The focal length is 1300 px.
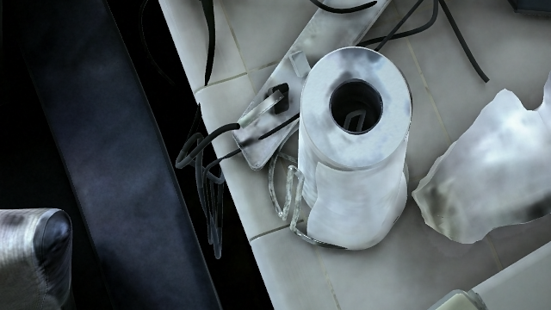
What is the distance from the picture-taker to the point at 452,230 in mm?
1167

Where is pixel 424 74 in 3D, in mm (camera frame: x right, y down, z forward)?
(143, -77, 1247)

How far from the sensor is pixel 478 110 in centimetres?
123.9

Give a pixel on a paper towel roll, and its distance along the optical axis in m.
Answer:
(355, 207), 1.069 m

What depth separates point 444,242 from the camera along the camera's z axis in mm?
1215

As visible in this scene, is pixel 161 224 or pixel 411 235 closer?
pixel 411 235

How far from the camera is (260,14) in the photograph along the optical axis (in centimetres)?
126.0

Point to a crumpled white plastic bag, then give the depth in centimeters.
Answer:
(516, 187), 117.4 centimeters

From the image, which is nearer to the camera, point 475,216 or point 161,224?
point 475,216

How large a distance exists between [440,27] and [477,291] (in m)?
0.417

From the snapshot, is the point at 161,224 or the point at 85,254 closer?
the point at 161,224

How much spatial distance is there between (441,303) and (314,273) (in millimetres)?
321

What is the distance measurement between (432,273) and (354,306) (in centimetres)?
8.0

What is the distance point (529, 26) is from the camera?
125.5 centimetres

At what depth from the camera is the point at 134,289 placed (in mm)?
1507

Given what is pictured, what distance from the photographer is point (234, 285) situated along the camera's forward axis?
7.001 ft

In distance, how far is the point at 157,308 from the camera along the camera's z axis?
4.933ft

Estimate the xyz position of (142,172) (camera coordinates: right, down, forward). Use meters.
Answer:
(-0.157, 0.021, 1.531)

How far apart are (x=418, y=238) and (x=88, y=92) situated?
1.682 feet
